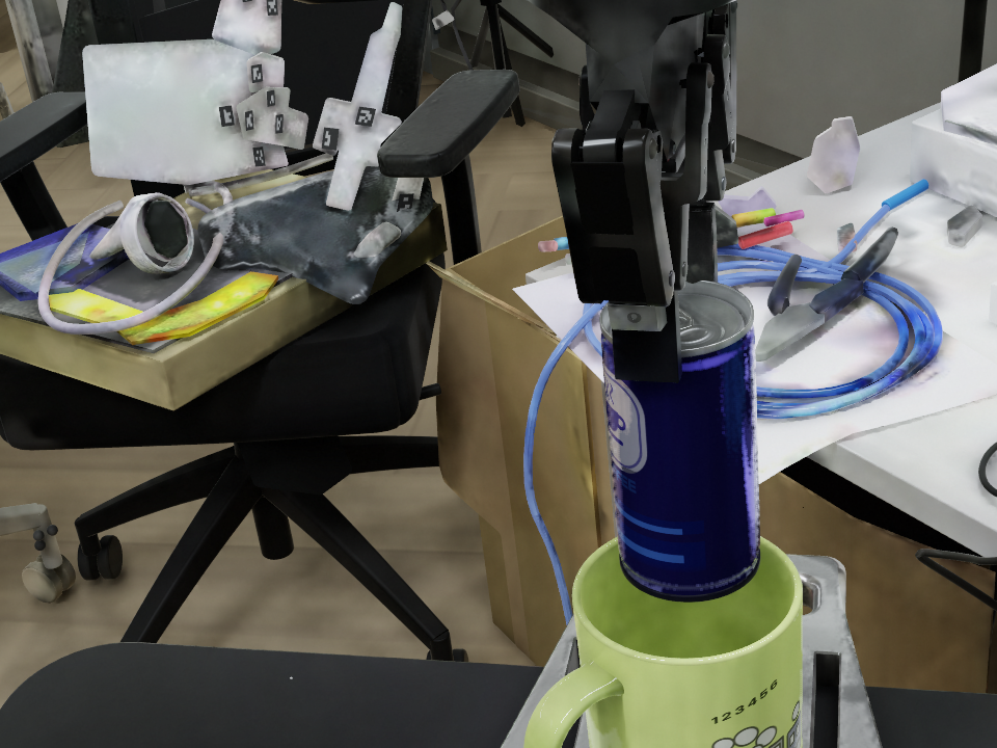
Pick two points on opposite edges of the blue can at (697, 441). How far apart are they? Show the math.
Actual size ~ 5.1 cm
Opposite edges: (609, 447), (757, 437)
Apparent size = sqrt((757 - 609)**2 + (447 - 437)**2) = 148 px
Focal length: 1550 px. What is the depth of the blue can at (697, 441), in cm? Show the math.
Distance from the camera = focal length * actual size / apparent size = 1550 * 5.1 / 148 = 53.4 cm
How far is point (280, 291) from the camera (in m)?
1.656
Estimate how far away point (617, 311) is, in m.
0.484
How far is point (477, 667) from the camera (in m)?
0.767
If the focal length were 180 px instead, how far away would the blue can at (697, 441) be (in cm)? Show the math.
Distance from the camera = focal length * actual size / apparent size = 180 * 5.1 / 148 = 6.2 cm
